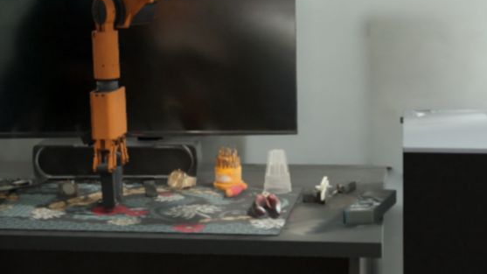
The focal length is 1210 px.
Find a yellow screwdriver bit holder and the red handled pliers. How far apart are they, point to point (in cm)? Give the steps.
Yellow screwdriver bit holder: at (228, 165), depth ≈ 225.8 cm
Red handled pliers: at (276, 202), depth ≈ 205.9 cm
Difference across the image ≈ 10.6 cm
Depth difference = 225.8 - 205.9 = 19.9 cm
Total distance = √(difference across the image² + depth difference²) = √(10.6² + 19.9²) = 22.5 cm
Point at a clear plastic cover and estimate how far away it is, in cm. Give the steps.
Location: (276, 166)
Opposite edges: (277, 149), (277, 193)
Size in the image = 193 - 149 = 44 px
True size ≈ 8.0 cm
Distance = focal length · true size / size in the image = 1210 · 8.0 / 44 = 220.0 cm
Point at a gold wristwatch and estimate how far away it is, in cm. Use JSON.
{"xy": [184, 181], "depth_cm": 226.2}
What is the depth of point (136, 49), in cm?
235.9
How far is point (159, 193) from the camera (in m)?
2.258
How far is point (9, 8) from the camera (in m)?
2.362
